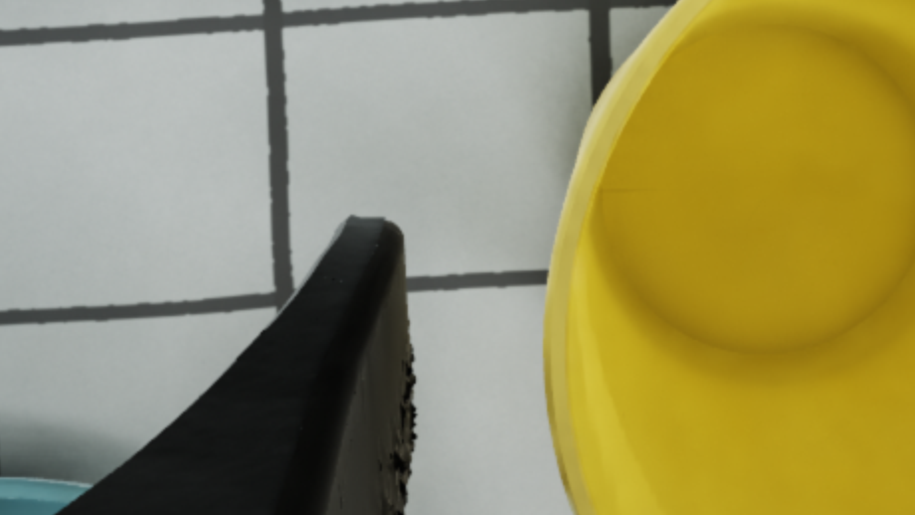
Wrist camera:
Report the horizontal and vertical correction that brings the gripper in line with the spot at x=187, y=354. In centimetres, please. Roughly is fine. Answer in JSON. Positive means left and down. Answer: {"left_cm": 8, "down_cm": 4}
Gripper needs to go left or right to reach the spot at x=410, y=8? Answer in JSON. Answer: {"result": "left"}
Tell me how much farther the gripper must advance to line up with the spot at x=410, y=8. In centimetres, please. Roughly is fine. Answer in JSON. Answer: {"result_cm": 6}
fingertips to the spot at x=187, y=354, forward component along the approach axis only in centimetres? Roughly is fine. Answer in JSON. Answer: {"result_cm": 4}
